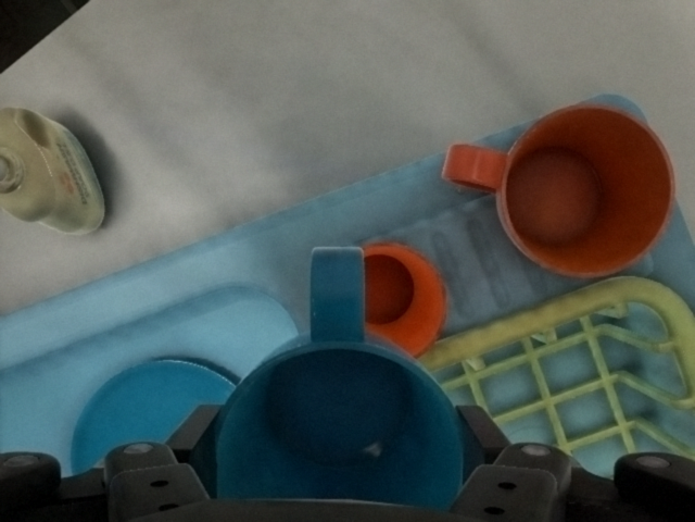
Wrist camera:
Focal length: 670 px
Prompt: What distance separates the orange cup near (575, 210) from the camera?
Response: Close to 26.5 centimetres.

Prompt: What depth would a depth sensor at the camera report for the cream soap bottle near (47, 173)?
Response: Close to 30.5 centimetres.

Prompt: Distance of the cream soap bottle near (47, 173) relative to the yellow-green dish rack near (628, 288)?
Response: My estimate is 25.7 centimetres.

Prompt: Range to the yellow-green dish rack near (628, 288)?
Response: It's 26.3 centimetres away.

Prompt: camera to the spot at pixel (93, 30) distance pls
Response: Depth: 36.6 centimetres.

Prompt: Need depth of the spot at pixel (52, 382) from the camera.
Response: Roughly 33.5 centimetres from the viewpoint.

